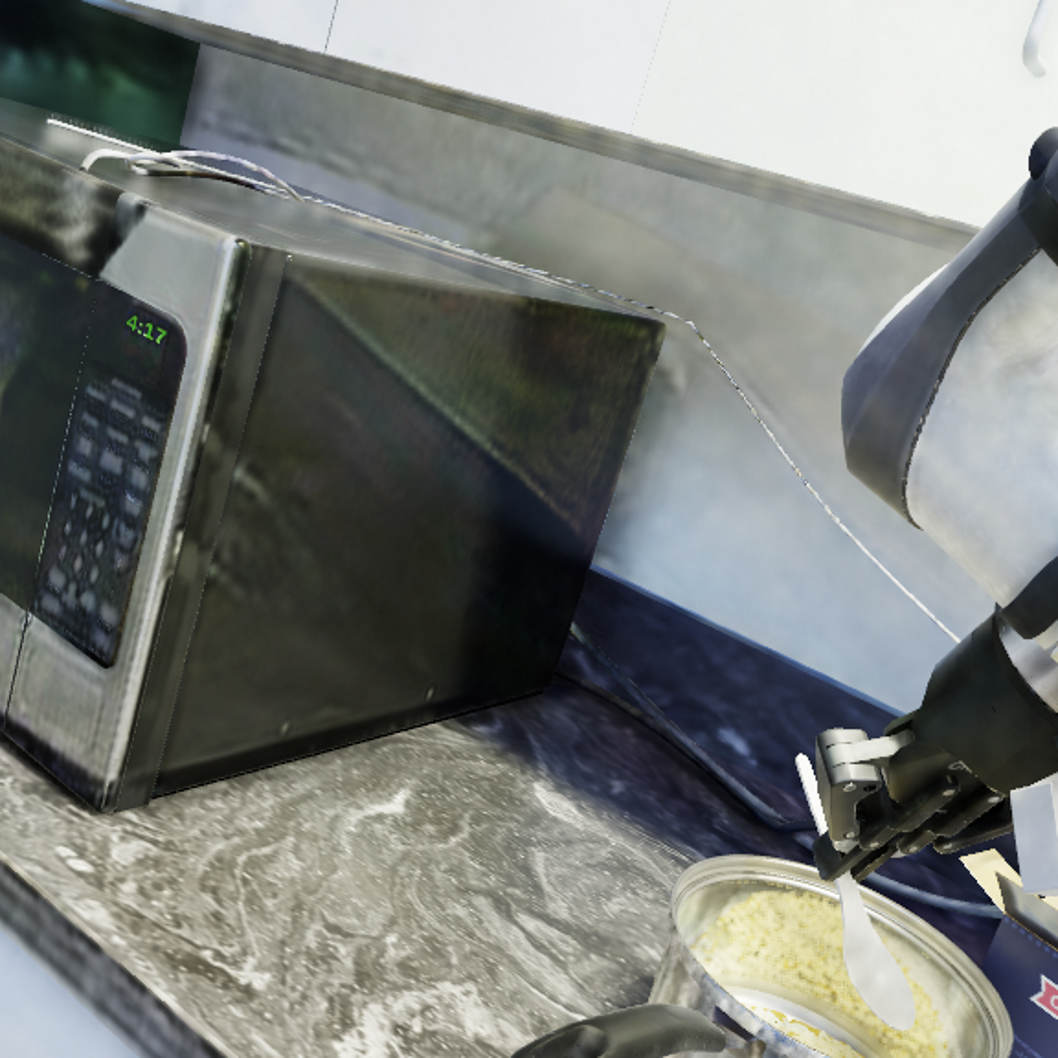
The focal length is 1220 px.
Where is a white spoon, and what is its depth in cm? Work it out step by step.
Position in the image: (875, 968)
Edges: (839, 903), (904, 1030)
Size in the image = sqrt((904 - 839)^2 + (1030 - 903)^2) = 143 px
Actual size ≈ 6.4 cm
Depth = focal length * actual size / size in the image = 1220 * 6.4 / 143 = 54.6 cm
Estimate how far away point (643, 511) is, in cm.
112.2
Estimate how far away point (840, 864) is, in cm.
59.6
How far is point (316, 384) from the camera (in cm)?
71.0
